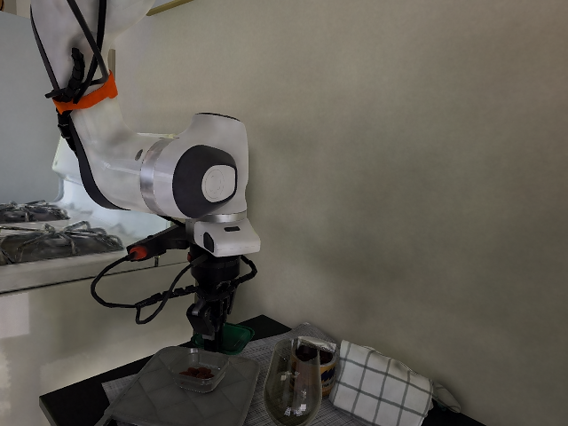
farther from lens, the glass cup at (290,368) or the surface at (138,200): The glass cup at (290,368).
farther from lens, the white checked towel at (400,399) or the surface at (84,100): The white checked towel at (400,399).
farther from lens, the surface at (185,134) or the surface at (197,329): The surface at (197,329).
farther from lens, the surface at (90,171) or the square green tub lid at (231,346): The square green tub lid at (231,346).
farther from lens, the surface at (414,384) or the surface at (113,123): The surface at (414,384).
